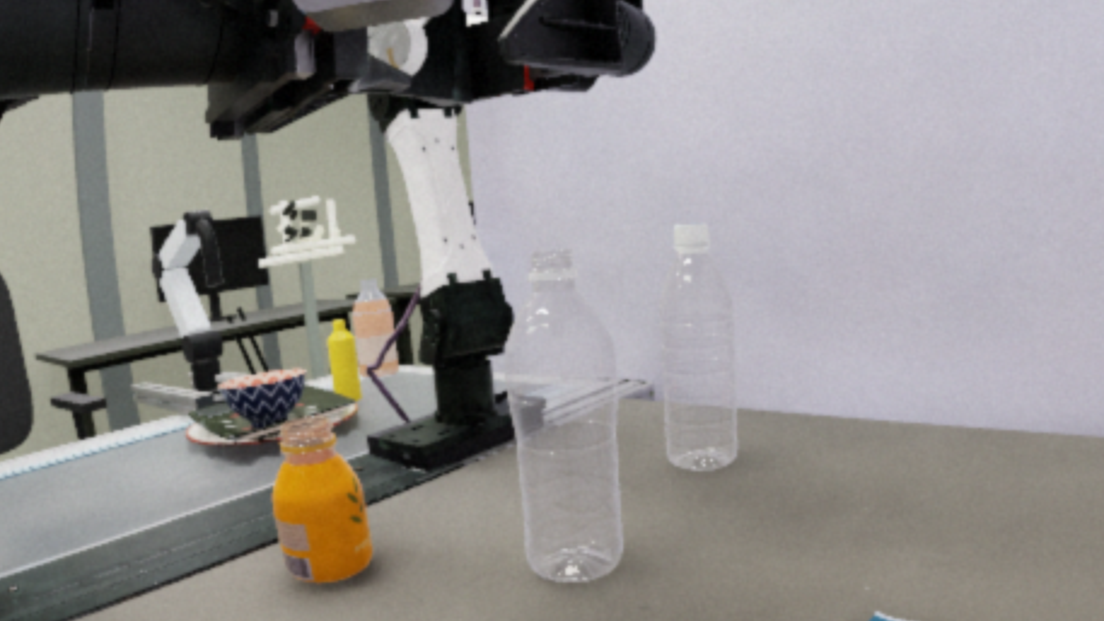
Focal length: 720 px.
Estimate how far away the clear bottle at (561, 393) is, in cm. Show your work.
True size ≈ 20.4 cm
Edges: (557, 249), (567, 581)
Size in the image = sqrt((567 - 557)^2 + (581 - 249)^2) = 332 px
Depth = focal length * true size / size in the image = 720 * 20.4 / 332 = 44.2 cm
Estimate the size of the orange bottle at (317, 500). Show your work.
True size ≈ 11.6 cm
Edges: (301, 418), (334, 582)
Size in the image = sqrt((334 - 301)^2 + (582 - 418)^2) = 167 px
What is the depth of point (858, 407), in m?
0.785
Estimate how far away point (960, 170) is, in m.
0.655
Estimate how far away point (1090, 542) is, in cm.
36.5
